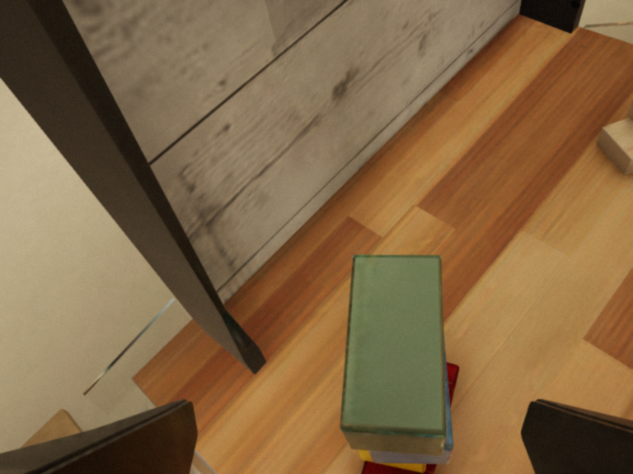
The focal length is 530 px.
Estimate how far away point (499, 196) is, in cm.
32.9
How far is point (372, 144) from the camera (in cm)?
35.5
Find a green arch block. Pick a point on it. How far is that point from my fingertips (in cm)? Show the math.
Where the fingertips would meet: pixel (360, 415), depth ≈ 12.0 cm
Green arch block: pixel (387, 318), depth ≈ 17.3 cm
Forward = object depth − fingertip depth = 17.3 − 12.0 = 5.3 cm
Right of the fingertips ≈ 1.3 cm
Down from the fingertips ≈ -1.4 cm
Straight-line distance = √(forward² + right² + down²) = √(5.3² + 1.3² + (-1.4)²) = 5.6 cm
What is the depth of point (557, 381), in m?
0.265
